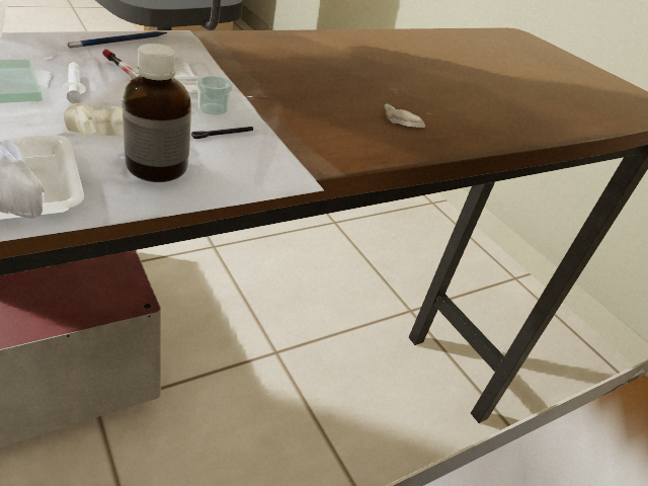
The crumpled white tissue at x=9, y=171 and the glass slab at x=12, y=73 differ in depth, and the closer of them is the crumpled white tissue.
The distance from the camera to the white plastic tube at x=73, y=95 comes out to 531 millimeters.
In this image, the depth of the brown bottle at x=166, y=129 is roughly 423 millimeters.
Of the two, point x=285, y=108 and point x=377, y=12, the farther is point x=377, y=12.
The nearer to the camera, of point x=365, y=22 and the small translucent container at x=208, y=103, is the small translucent container at x=208, y=103.
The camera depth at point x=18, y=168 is 381 millimeters.
